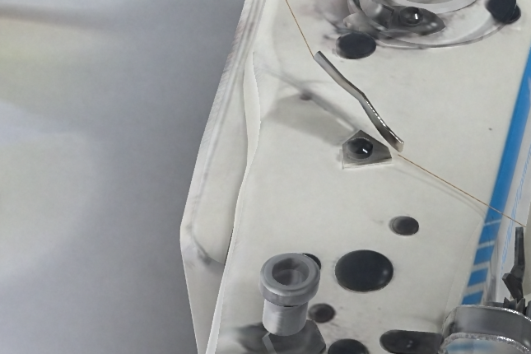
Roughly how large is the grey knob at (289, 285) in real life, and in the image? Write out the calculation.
Actual size ≈ 2.4 cm
Edge pixels: (289, 252), (289, 335)
Apparent size = 335 - 252 = 83 px
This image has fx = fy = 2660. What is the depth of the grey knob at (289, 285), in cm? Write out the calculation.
Distance = focal length * actual size / apparent size = 2660 * 2.4 / 83 = 76.9 cm
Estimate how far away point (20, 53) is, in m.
1.21
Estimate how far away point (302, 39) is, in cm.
87.0
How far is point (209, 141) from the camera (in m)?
0.85
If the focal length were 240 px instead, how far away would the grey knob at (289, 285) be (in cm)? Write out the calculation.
Distance = focal length * actual size / apparent size = 240 * 2.4 / 83 = 6.9 cm
